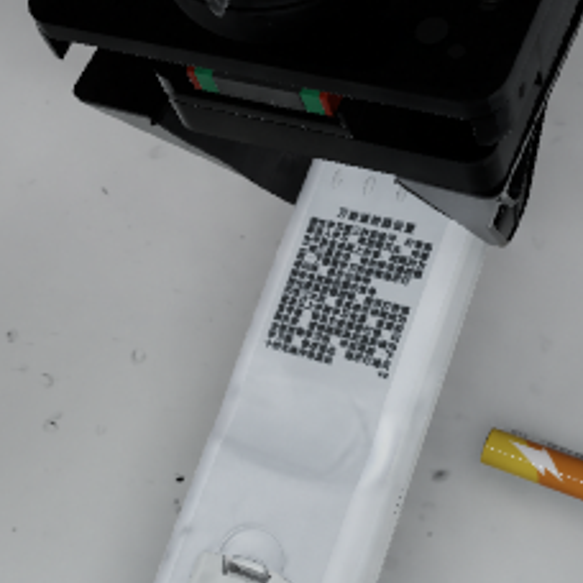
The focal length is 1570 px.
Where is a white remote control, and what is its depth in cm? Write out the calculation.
Location: (308, 443)
Edge pixels: (227, 390), (416, 460)
Size in pixels = sqrt((416 - 227)**2 + (460 - 390)**2) = 202 px
True size ~ 4.8 cm
Distance from the camera = focal length * true size / size in pixels = 1570 * 4.8 / 202 = 37.3 cm
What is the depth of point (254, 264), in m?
0.462
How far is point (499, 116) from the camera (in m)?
0.275
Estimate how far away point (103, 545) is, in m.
0.424
